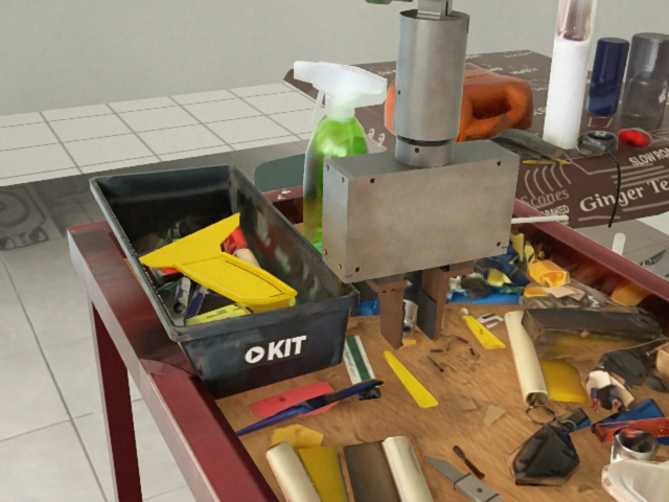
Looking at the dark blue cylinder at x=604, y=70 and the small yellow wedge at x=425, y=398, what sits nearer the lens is the small yellow wedge.
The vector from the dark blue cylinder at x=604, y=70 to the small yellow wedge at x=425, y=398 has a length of 1228 mm.
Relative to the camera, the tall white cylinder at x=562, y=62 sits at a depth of 1455 mm.
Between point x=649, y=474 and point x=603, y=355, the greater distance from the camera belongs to point x=603, y=355.
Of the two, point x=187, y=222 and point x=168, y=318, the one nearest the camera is point x=168, y=318.
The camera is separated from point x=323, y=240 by 613 mm.
